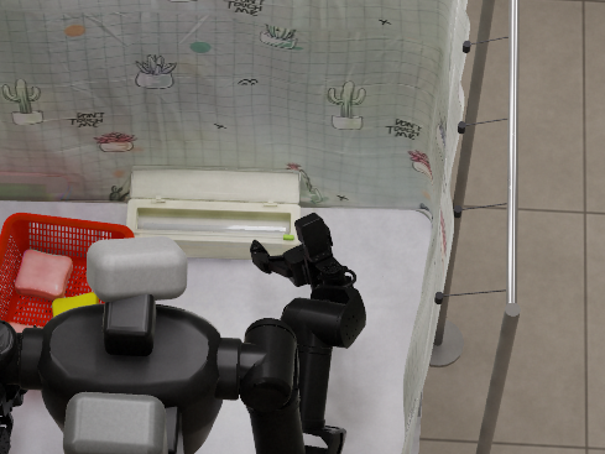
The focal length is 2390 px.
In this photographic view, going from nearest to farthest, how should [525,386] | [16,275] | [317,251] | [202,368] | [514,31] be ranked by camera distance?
[514,31] → [202,368] → [317,251] → [16,275] → [525,386]

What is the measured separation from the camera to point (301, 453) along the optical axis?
160.99 inches

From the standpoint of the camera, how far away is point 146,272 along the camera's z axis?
3852mm

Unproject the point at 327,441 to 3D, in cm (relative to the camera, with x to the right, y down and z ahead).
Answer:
(4.3, 37.5, 419.1)

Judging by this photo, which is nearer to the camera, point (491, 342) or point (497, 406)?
point (497, 406)

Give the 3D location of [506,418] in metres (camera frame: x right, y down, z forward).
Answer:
(0.456, 0.428, 5.338)

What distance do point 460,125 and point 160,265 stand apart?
0.600m

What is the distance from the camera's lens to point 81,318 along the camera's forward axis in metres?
3.935

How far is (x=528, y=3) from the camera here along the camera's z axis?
5882 millimetres

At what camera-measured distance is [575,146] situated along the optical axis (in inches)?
223.81

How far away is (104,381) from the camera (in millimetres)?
3882

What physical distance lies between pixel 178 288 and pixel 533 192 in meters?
1.903

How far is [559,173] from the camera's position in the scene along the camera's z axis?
5648 millimetres

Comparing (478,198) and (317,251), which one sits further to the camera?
(478,198)

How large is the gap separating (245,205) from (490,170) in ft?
3.754

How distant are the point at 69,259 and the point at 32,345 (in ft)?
2.345

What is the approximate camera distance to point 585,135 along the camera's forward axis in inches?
224.42

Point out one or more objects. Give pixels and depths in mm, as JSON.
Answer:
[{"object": "wrap roll", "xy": [140, 218], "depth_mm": 4649}, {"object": "red basket", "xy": [21, 240], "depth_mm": 4633}, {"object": "pink block", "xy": [36, 278], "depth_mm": 4605}]
